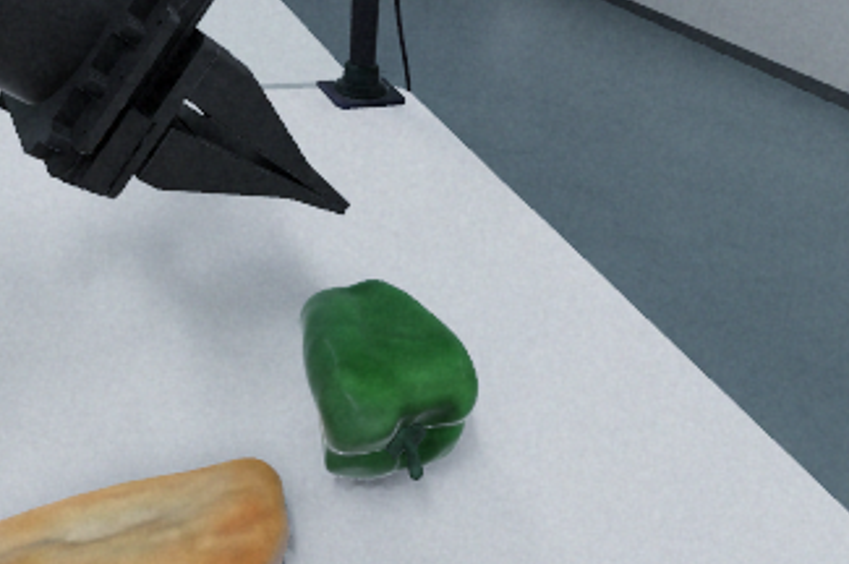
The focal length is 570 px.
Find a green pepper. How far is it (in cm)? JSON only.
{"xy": [416, 374], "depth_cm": 22.3}
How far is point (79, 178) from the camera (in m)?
0.175
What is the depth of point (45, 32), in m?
0.169
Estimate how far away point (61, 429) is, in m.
0.250
